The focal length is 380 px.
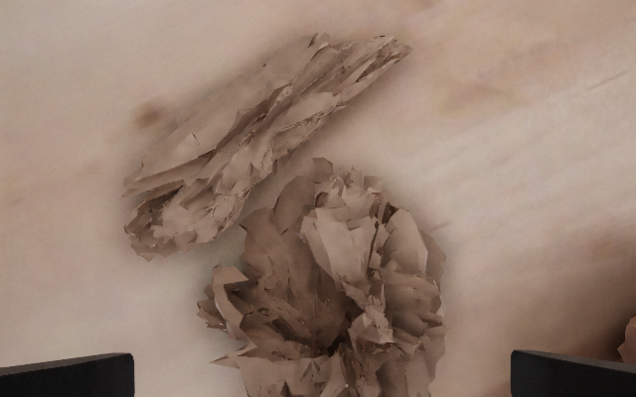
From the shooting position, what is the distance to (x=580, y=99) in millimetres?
121

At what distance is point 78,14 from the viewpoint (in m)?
0.12

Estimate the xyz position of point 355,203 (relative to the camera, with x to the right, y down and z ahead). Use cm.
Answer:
(0.9, 0.1, 8.9)

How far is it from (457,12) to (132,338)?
14.9cm

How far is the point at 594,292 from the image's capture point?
4.97 inches

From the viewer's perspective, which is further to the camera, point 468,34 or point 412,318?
point 468,34

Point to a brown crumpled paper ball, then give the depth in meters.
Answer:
(381, 328), 0.084 meters

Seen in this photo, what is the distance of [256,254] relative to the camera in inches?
4.69

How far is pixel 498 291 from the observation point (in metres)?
0.13

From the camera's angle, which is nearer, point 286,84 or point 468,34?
point 286,84

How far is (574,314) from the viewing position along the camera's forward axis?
127 millimetres

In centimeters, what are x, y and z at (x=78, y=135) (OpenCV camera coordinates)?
(-7.7, -2.0, 12.0)

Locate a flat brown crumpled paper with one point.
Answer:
(210,197)

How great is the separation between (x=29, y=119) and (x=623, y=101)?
0.19 metres

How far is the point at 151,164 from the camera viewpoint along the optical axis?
9.8 cm

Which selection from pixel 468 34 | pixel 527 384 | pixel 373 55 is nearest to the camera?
pixel 527 384

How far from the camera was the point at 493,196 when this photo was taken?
0.12 meters

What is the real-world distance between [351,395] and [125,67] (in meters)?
0.11

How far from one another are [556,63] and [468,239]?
6.3 cm
